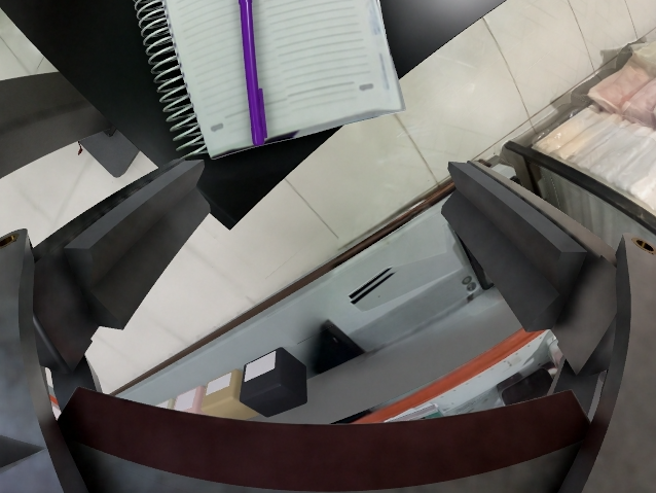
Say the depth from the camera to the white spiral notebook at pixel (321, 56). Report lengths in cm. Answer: 18.2 cm.
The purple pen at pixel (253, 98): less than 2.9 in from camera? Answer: No.
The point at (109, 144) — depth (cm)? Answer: 84.1 cm.
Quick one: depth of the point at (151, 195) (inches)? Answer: 2.6 in.
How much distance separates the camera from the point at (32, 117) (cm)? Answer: 37.9 cm.
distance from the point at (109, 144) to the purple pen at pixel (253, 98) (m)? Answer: 0.992 m.
